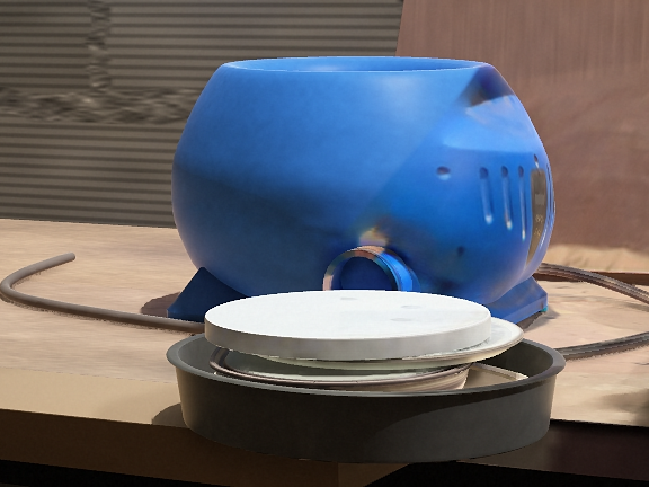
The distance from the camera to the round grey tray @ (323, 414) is 1.05 meters.
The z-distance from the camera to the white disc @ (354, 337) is 1.08 meters.
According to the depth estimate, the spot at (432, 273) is 1.33 meters from the camera.
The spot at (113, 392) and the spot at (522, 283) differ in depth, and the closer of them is the spot at (113, 392).
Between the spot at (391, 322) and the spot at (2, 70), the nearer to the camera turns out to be the spot at (391, 322).
